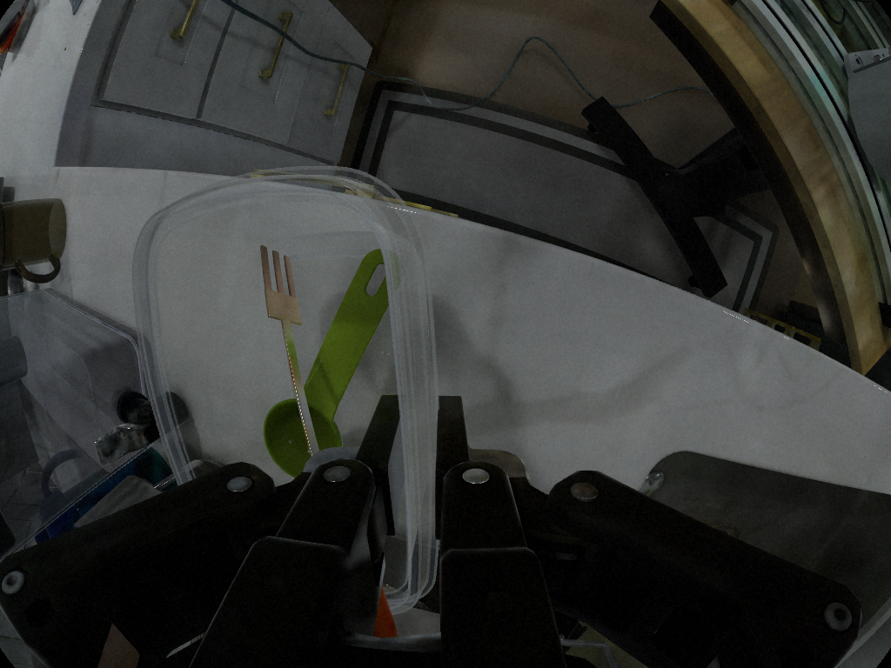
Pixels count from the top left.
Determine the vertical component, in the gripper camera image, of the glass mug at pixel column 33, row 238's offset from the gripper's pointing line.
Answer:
To bring the jaws onto the glass mug at pixel column 33, row 238 vertically in the wrist view, the gripper should travel 9.6 cm up.
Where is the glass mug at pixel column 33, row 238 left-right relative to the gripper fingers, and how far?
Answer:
The sideways correction needed to align the end effector with the glass mug at pixel column 33, row 238 is 40.7 cm to the left.
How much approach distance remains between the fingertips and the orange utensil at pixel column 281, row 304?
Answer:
The orange utensil at pixel column 281, row 304 lies ahead of the gripper tips, along the gripper axis, by 4.1 cm.
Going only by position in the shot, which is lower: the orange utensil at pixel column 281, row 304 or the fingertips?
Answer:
The fingertips are lower in the shot.
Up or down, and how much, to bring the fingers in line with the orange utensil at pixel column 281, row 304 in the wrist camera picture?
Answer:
For the arm to point straight at the orange utensil at pixel column 281, row 304, its up/down shift in the gripper's own frame is 3.0 cm up.
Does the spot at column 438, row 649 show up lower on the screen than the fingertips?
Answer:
Yes.
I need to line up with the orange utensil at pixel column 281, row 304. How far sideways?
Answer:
The side-to-side move that centers the gripper on the orange utensil at pixel column 281, row 304 is 5.9 cm to the left.
